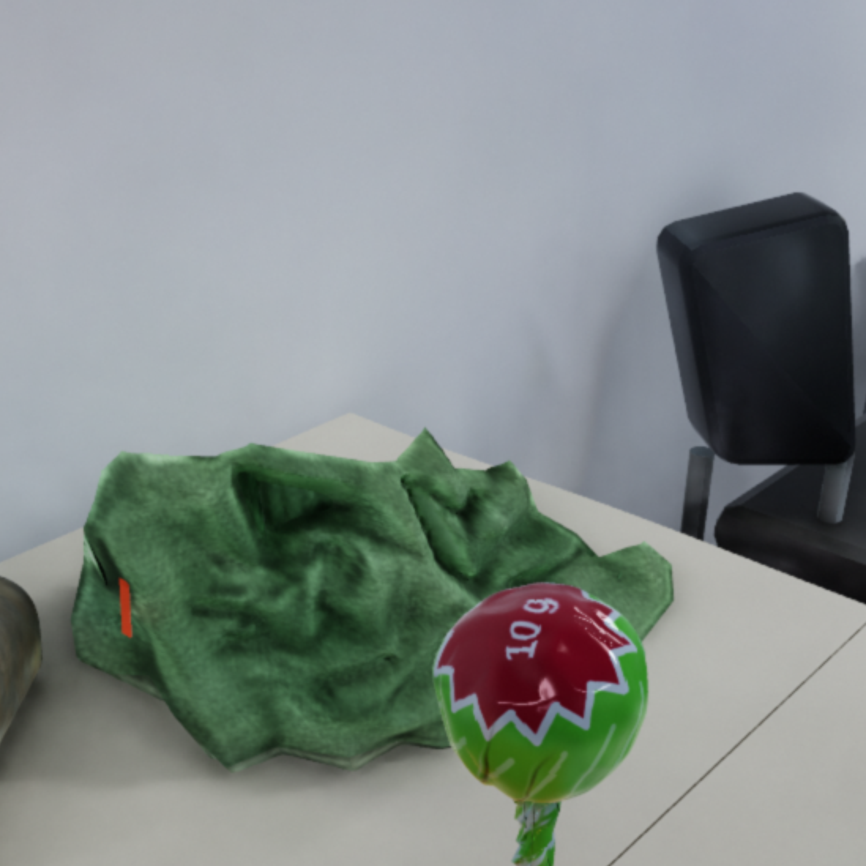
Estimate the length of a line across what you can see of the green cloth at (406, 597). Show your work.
Real span ≈ 32.5 cm
Edge pixels: (71, 624), (671, 577)
Span in pixels = √((671 - 71)² + (624 - 577)²) = 602 px
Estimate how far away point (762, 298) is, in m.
0.931
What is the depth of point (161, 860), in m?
0.478
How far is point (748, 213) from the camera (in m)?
0.943
